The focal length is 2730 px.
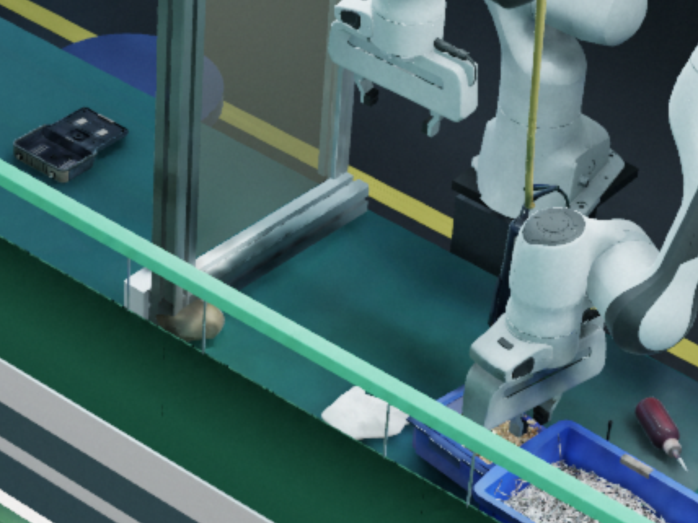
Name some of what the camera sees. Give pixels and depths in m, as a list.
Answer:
- black casing (59, 140): 3.715 m
- red glue bottle (658, 430): 3.280 m

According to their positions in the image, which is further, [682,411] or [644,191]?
[644,191]

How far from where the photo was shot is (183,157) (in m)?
3.265

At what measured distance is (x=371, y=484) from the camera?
8.612 ft

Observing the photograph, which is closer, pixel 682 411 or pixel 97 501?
pixel 97 501

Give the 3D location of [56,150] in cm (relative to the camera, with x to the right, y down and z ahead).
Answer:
(-39.7, -15.0, 370.6)

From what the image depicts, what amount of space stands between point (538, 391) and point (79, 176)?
2.669ft

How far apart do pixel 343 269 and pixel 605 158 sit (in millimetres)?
433

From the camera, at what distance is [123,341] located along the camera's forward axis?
2.776 m

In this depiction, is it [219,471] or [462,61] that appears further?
[462,61]

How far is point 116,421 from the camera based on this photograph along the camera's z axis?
2847 millimetres

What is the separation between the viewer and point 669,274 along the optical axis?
3012 millimetres

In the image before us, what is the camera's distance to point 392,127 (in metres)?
5.164

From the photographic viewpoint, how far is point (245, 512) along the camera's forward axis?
155.6cm

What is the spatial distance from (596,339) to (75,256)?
73.1 centimetres

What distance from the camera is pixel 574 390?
338.2 cm

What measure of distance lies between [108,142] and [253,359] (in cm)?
47.1

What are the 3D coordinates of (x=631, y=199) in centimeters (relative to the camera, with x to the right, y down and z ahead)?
(52.2, -11.4, 502.7)
